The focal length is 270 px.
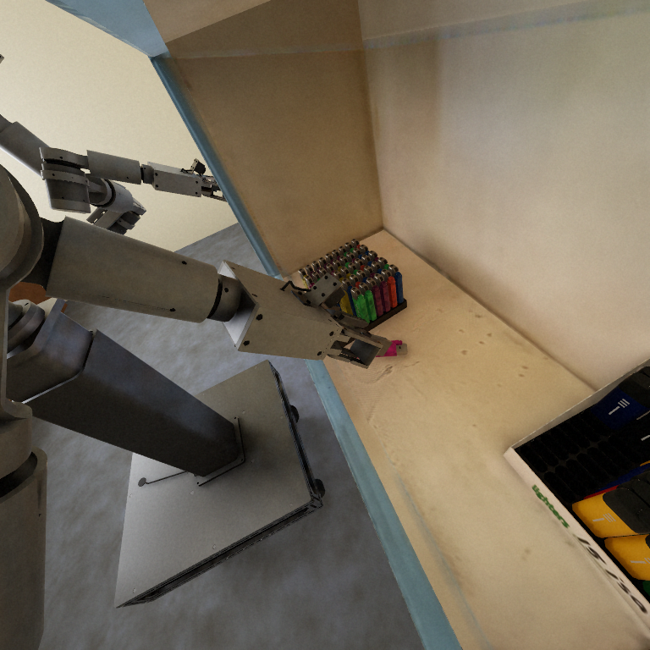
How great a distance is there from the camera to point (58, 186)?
1.610ft

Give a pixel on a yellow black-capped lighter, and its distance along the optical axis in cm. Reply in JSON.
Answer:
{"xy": [628, 508], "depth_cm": 17.3}

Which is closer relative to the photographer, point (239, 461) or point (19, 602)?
point (19, 602)

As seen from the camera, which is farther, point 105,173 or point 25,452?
point 105,173

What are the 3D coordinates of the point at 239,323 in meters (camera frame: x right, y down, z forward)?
(-0.065, -0.001, 0.205)

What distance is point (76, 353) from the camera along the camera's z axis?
50.4cm

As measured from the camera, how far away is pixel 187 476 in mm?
916

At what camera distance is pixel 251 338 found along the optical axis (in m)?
0.20

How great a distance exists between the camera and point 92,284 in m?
0.15

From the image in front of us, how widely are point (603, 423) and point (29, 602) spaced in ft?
1.41

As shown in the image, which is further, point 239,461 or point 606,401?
point 239,461

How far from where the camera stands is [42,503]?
0.13 metres

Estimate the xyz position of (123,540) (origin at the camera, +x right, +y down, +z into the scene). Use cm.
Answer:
(-62.9, 67.4, 84.0)

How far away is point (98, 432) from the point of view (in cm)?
58.6

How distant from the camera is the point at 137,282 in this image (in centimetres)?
16.0

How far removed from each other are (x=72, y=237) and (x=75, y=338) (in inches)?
20.45

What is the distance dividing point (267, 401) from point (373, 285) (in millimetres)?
780

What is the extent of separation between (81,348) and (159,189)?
0.36m
